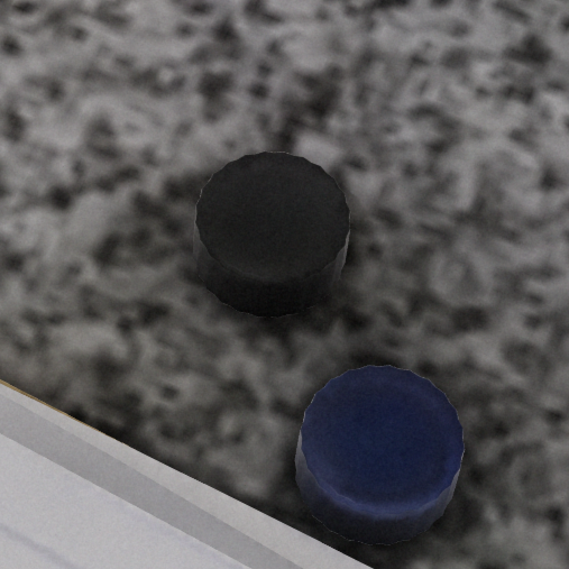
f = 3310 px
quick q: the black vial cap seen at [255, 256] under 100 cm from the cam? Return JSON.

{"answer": true}

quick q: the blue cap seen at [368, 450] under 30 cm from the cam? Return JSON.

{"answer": false}

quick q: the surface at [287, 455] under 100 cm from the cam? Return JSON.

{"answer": true}

